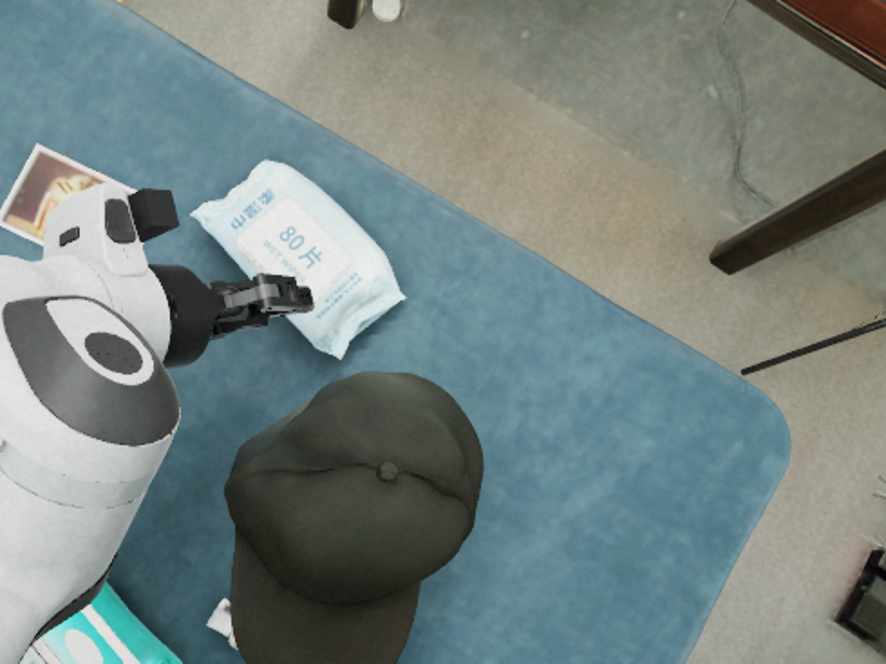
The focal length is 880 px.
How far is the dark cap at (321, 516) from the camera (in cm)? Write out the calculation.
True size ~ 15.4 cm
Endpoints: (233, 466), (426, 577)
Size in pixels = sqrt((426 - 233)**2 + (577 - 466)**2) = 223 px
Distance from the camera = focal length * true size / size in pixels = 880 * 15.4 / 223 = 60.8 cm
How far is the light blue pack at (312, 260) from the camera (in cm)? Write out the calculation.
True size ~ 19.0 cm
Endpoints: (240, 184), (372, 323)
Size in pixels = sqrt((372 - 240)**2 + (323 - 184)**2) = 192 px
Distance from the camera = focal length * true size / size in pixels = 880 * 19.0 / 192 = 87.1 cm
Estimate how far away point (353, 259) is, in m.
0.85
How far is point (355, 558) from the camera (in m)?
0.57
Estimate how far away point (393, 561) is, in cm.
58.5
